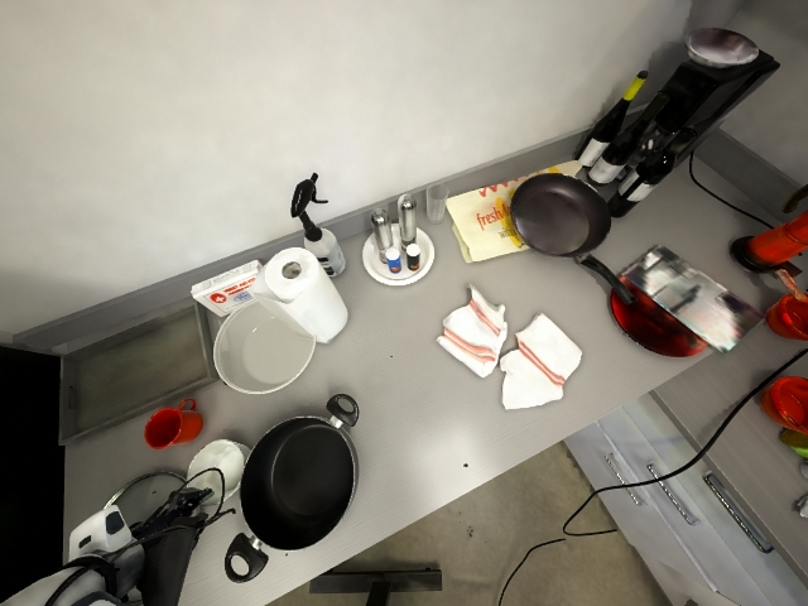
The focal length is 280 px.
1. What's the as-the-crow-flies distance from the silvery rectangular slab at column 665, row 282 to the white paper towel roll at column 293, row 293?
102 centimetres
2. Whats the length of the white towel at column 538, row 361
26 centimetres
3. Can you tell whether the white towel at column 538, row 361 is broader than 30 centimetres? Return a boolean.
false
4. Of the white paper towel roll and the white towel at column 538, row 361, which has the smaller depth?
the white paper towel roll
5. What is the direct line distance between the white towel at column 538, row 361 and the white plastic bowl at column 244, row 356?
82 centimetres
6. Which one is more in the foreground, the white plastic bowl at column 244, row 356 or the black frying pan?
the white plastic bowl
